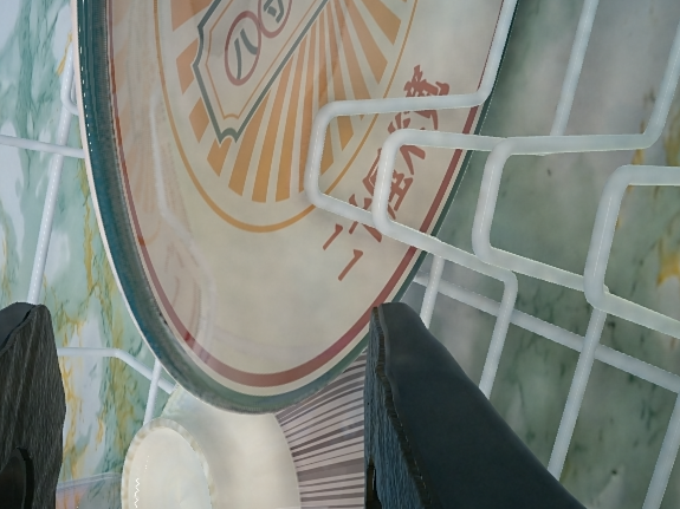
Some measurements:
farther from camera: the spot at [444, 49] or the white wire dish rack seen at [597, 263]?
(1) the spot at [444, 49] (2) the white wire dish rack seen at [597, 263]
1
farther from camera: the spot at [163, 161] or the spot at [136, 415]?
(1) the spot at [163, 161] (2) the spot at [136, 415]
2
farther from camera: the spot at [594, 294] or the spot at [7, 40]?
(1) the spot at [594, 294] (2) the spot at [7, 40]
2
